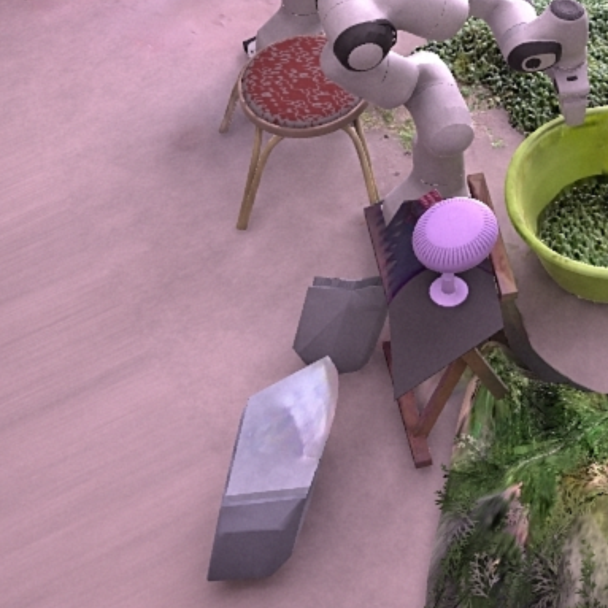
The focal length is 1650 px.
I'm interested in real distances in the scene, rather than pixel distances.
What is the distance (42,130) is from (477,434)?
4.416 ft

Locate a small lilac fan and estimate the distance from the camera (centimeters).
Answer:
[446, 250], 301.1 centimeters

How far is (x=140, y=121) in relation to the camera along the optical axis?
12.723 ft

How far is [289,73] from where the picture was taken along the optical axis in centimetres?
353.1

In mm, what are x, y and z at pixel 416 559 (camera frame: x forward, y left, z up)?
(3116, -213, -482)

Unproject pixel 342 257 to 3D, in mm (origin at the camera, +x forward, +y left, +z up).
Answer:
(3571, -83, 100)

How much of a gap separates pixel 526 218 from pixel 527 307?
0.189 metres

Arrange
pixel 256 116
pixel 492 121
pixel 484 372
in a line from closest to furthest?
pixel 484 372
pixel 256 116
pixel 492 121

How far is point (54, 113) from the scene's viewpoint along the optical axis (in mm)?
3921

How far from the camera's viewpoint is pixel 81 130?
387.8 centimetres

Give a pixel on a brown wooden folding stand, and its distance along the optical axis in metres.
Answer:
(477, 362), 3.117 metres

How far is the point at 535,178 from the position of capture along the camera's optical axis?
3.506 metres

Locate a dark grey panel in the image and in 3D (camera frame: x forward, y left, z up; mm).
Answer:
(432, 334), at (3023, -236, -56)

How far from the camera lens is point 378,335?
3327 millimetres

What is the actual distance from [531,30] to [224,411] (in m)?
0.982

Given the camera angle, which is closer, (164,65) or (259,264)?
(259,264)

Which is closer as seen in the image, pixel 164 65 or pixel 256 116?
pixel 256 116

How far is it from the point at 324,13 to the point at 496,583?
3.594ft

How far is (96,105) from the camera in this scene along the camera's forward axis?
3.924 meters

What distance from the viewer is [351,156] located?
3747 millimetres
